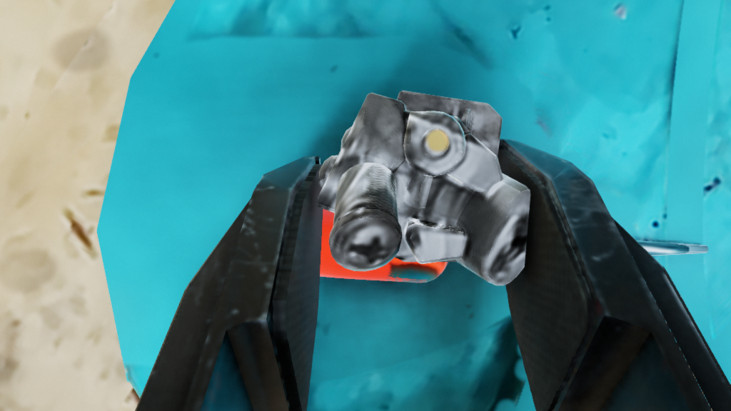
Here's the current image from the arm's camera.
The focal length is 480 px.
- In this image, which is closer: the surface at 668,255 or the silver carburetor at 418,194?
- the silver carburetor at 418,194
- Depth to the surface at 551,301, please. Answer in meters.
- 0.07 m
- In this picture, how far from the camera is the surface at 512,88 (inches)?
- 6 in
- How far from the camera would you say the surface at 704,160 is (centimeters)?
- 14 cm
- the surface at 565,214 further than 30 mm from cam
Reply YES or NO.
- YES
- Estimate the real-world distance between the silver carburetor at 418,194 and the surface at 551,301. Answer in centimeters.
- 3 cm
